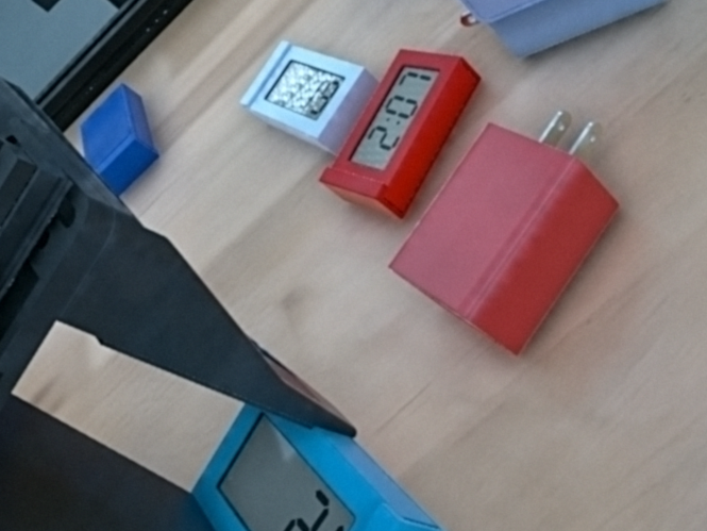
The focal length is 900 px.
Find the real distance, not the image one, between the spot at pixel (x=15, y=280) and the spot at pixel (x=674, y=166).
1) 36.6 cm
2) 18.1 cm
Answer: 2) 18.1 cm
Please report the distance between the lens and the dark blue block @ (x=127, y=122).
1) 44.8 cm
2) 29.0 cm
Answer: 1) 44.8 cm
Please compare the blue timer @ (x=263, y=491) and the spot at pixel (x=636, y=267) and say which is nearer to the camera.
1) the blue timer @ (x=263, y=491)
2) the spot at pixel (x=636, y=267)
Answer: 1) the blue timer @ (x=263, y=491)
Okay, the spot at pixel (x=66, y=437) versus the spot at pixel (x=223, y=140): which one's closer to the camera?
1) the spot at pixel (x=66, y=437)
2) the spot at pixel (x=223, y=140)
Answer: 1) the spot at pixel (x=66, y=437)
